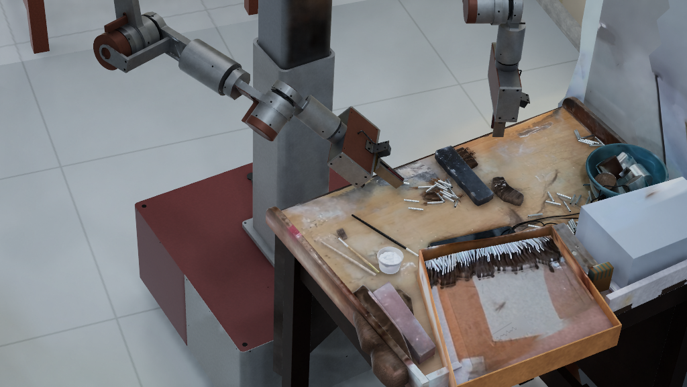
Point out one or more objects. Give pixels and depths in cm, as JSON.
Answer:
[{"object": "dark grey slab", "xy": [468, 185], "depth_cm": 293.2}, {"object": "shallow orange-brown tray", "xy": [514, 318], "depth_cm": 263.4}, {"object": "pink block", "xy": [391, 302], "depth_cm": 266.2}]

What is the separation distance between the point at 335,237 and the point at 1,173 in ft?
5.442

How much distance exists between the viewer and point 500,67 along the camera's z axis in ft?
9.211

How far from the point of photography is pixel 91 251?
393.2cm

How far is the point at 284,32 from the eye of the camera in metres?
3.065

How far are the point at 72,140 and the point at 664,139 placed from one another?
6.431 feet

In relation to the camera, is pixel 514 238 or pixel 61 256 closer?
pixel 514 238

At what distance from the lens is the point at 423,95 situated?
4519mm

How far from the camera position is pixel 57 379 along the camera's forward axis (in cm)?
358.7

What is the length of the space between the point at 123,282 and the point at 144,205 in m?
0.317

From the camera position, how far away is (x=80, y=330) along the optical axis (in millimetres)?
3714

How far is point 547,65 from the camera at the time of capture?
15.314 feet

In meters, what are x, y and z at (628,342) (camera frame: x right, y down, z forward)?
(0.630, 0.329, 3.185)

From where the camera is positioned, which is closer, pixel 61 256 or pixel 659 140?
pixel 659 140

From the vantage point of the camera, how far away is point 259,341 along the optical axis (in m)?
3.295

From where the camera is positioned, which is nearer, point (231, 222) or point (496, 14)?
point (496, 14)

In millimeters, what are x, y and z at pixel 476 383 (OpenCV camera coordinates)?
(231, 328, 2493)

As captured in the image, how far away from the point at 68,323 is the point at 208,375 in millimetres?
441
